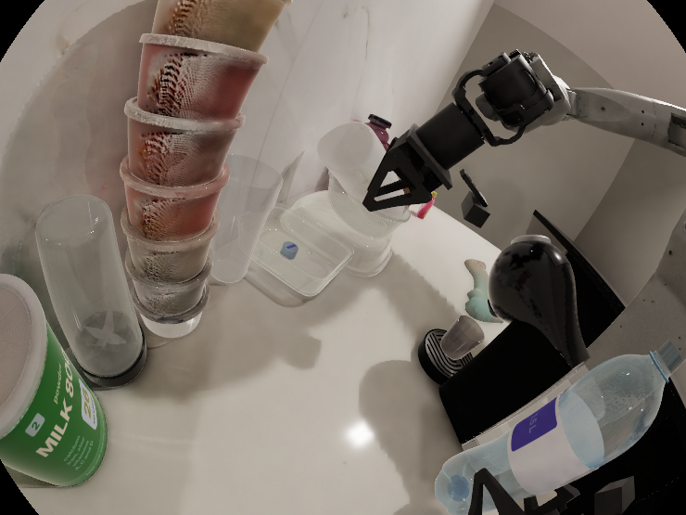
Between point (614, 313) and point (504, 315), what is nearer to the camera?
point (504, 315)

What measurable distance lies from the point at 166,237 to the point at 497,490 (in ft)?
1.138

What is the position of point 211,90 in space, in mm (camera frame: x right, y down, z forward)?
(-78, -99, 129)

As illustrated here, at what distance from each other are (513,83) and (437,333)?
383mm

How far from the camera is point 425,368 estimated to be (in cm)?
38.3

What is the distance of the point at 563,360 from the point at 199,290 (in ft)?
1.268

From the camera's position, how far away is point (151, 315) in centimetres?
22.6

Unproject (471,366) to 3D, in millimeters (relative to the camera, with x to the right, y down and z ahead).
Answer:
(172, 145, 321)

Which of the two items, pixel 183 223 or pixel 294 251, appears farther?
pixel 294 251

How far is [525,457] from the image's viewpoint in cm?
14.9

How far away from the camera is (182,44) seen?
0.321 ft

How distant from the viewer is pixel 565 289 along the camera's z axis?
9.34 inches

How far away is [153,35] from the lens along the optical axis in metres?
0.092

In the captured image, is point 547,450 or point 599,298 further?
point 599,298

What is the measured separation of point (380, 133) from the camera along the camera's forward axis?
0.620 meters

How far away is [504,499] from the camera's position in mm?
134

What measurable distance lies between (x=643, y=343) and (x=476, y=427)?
417 millimetres
